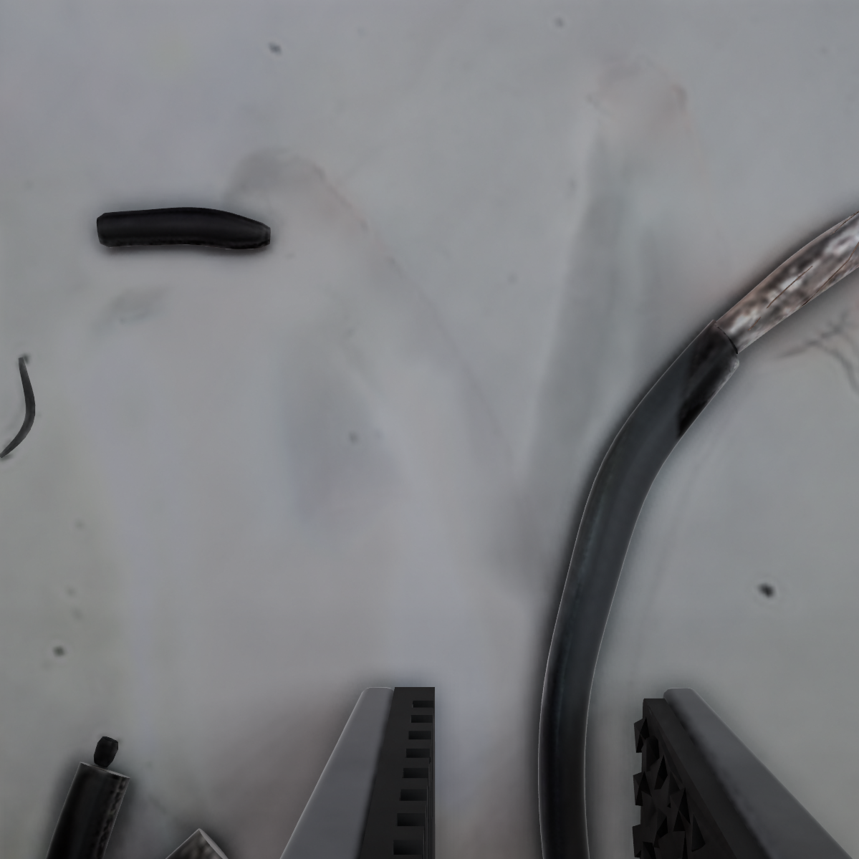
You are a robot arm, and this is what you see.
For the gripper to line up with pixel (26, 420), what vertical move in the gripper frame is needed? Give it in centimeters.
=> Moving 3.8 centimeters up aligns it.
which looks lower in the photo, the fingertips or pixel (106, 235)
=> The fingertips are lower in the photo.
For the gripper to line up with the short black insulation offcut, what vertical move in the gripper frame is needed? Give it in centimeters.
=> Moving 5.8 centimeters up aligns it.
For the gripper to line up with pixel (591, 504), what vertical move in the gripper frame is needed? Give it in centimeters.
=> Moving 2.9 centimeters up aligns it.
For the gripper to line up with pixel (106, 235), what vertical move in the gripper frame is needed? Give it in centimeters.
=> Moving 5.8 centimeters up aligns it.
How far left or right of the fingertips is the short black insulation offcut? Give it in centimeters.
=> Close to 3.2 centimeters to the left.
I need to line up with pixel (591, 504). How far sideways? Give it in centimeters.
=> Estimate: 0.7 centimeters to the right.
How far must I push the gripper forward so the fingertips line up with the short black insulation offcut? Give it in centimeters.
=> Estimated 1.0 centimeters.
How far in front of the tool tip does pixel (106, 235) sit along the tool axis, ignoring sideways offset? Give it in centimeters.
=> About 1.1 centimeters along the axis.
